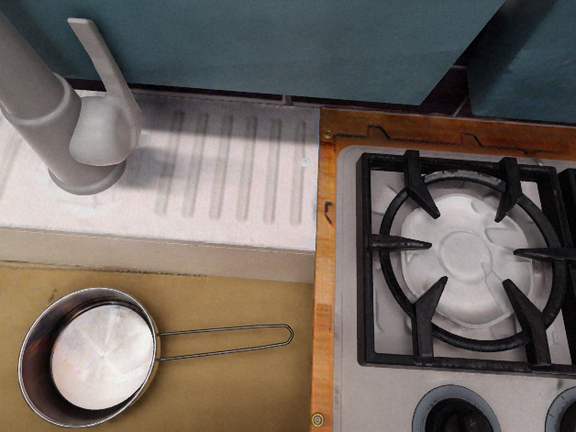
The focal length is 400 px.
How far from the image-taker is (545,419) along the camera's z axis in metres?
0.23

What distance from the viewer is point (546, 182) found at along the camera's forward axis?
27.9cm

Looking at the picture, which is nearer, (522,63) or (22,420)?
(522,63)

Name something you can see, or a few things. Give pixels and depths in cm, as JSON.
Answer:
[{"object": "faucet lever handle", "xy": [100, 146], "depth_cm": 23.2}]

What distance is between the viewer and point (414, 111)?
30.9 cm

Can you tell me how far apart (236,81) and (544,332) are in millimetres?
230

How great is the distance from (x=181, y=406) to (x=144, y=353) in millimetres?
51

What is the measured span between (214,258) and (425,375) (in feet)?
0.54

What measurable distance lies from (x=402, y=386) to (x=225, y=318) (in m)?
0.16

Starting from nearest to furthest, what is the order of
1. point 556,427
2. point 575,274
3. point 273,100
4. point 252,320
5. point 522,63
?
point 522,63 < point 556,427 < point 575,274 < point 273,100 < point 252,320

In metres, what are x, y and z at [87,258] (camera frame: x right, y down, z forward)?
(-0.164, 0.035, 0.328)

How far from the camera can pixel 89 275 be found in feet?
1.15

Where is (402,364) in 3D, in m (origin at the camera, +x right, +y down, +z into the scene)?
(0.064, 0.084, 0.226)

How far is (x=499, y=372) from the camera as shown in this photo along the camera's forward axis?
0.23 meters

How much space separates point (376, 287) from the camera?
0.26 meters

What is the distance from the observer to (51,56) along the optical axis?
22.6cm

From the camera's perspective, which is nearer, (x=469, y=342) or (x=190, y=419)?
(x=469, y=342)

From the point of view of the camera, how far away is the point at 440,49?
0.660 feet
